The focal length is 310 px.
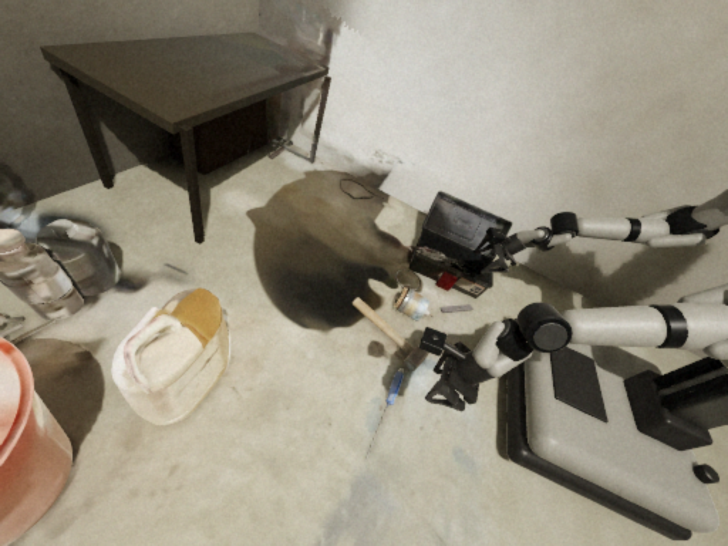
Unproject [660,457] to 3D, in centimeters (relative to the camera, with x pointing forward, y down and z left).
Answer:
(78.6, 47.1, -75.8)

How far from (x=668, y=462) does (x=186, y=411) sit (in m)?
1.189

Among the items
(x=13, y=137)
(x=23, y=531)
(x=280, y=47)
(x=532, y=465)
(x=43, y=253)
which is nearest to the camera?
(x=23, y=531)

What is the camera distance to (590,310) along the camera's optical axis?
0.468 m

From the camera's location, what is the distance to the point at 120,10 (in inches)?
35.41

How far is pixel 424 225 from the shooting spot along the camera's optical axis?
1.352 m

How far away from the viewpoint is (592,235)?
2.743 ft

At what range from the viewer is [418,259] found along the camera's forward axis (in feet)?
3.937

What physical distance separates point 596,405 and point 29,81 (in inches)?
68.45

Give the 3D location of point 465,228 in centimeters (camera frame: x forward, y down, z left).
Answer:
(134.4, -19.6, -44.5)

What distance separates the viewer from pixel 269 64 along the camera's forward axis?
1.142 m

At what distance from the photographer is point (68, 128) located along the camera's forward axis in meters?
0.942

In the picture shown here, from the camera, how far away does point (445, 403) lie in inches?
23.01

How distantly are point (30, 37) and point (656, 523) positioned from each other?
1993mm

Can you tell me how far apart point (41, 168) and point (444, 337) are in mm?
1266

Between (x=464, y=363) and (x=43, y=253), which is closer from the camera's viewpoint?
(x=464, y=363)

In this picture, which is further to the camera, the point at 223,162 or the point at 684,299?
the point at 223,162
